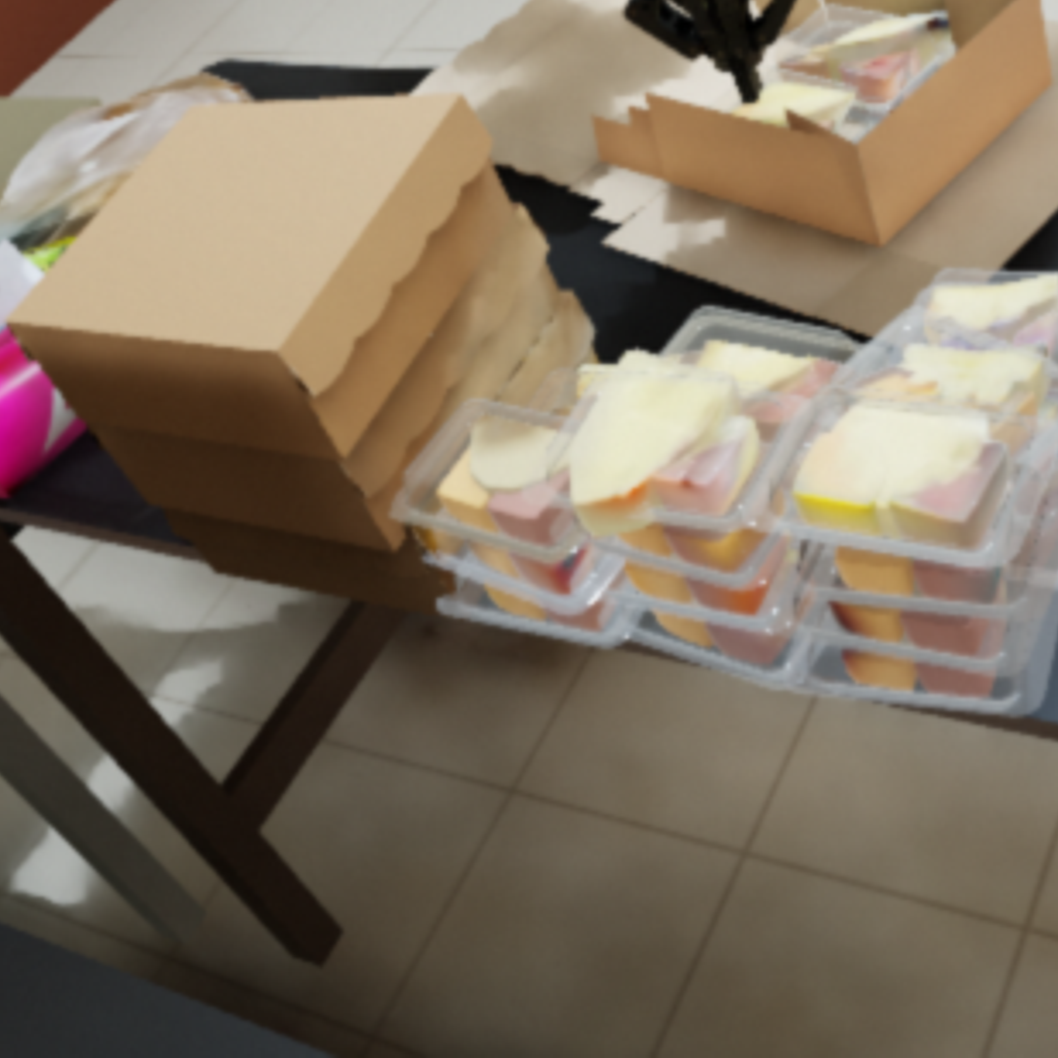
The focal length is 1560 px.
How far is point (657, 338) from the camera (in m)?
1.095
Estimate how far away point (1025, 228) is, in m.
1.059
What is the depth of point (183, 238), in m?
0.878
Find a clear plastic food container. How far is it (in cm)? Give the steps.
Position in the image: (936, 499)
Endpoints: (780, 450), (1042, 494)
Size in the image = sqrt((1042 - 780)^2 + (494 - 450)^2) = 266 px
Actual size ≈ 12.2 cm
Distance from the camera = focal length * actual size / size in the image = 1560 * 12.2 / 266 = 71.5 cm
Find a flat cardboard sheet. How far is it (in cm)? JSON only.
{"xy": [760, 245], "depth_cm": 113.3}
